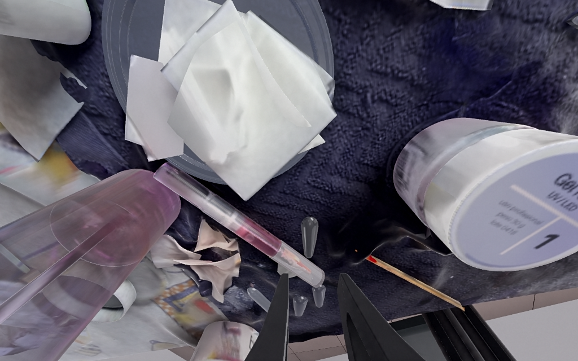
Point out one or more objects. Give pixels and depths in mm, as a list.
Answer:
- stained crumpled tissue (164, 251): 123 mm
- pink cuticle oil pen (236, 225): 110 mm
- round plastic dish (119, 20): 76 mm

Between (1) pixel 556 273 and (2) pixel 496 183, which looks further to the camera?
(1) pixel 556 273

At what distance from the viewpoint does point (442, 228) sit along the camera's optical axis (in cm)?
6.8

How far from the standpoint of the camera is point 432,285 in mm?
140

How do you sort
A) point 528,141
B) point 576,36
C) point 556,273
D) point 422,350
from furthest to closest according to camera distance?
point 422,350 > point 556,273 > point 576,36 > point 528,141

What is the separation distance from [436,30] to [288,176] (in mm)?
89

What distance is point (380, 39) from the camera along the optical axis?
0.258ft

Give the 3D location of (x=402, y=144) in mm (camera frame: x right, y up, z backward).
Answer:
(59, 19, -97)

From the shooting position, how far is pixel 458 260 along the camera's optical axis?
0.133 m

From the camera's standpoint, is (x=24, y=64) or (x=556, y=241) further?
(x=24, y=64)

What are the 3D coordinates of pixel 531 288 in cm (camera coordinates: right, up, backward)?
(18.0, -8.0, -13.9)

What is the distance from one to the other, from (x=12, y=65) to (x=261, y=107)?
122 mm

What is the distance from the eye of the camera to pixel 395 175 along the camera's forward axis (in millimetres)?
99

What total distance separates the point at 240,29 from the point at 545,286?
9.98 inches

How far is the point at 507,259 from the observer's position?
0.069 m

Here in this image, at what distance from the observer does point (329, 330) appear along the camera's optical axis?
17.7 centimetres

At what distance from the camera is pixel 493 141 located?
6.2 cm

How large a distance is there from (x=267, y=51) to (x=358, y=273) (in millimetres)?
153
